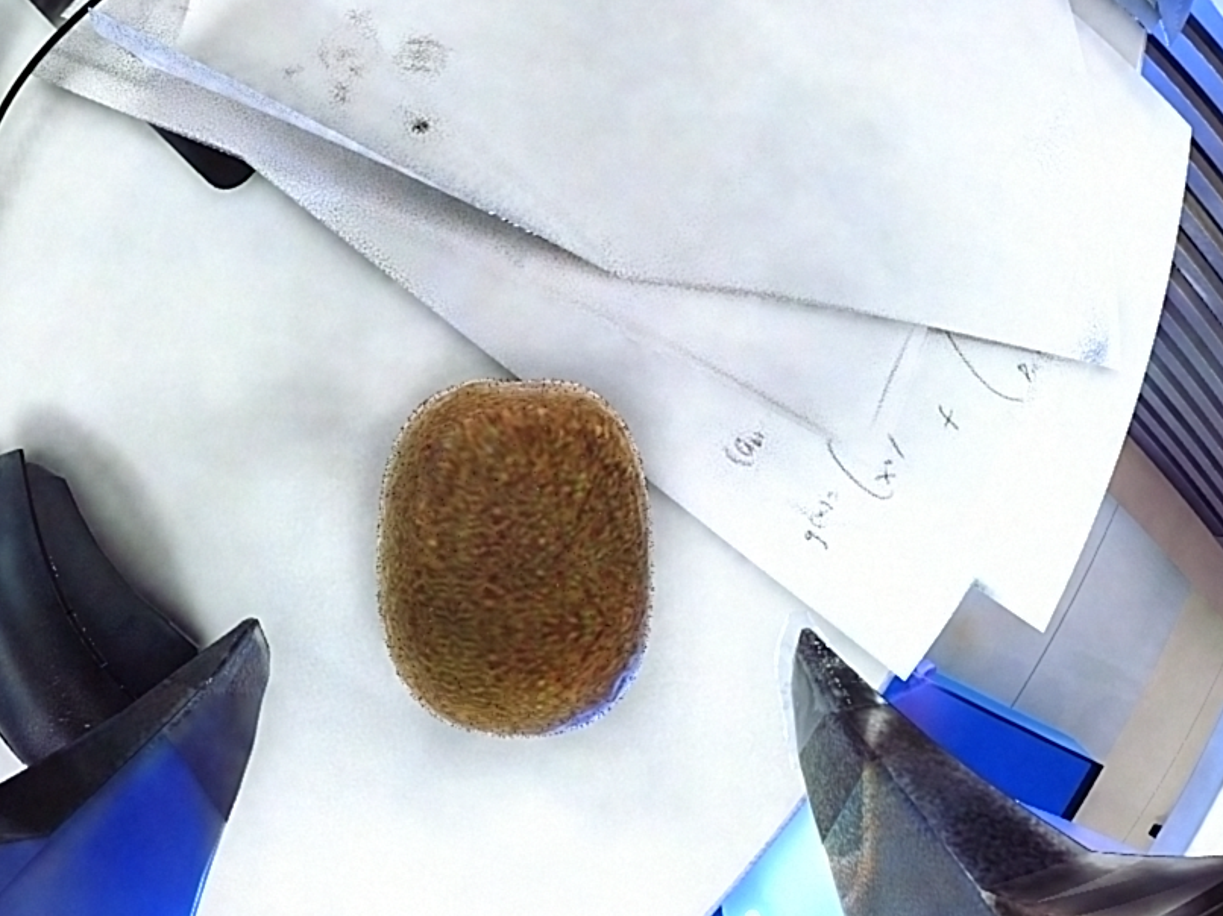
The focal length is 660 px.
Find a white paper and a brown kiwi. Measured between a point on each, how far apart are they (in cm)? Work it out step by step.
White paper: pixel (936, 146), depth ≈ 15.8 cm
Brown kiwi: pixel (474, 605), depth ≈ 9.8 cm
Offset across the image ≈ 15.7 cm
Depth offset = 15.8 − 9.8 = 6.0 cm
Distance = √(offset across the image² + depth offset²) = √(15.7² + 6.0²) = 16.8 cm
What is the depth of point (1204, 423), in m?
0.745
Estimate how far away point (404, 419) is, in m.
0.152
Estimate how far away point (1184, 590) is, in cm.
94.4
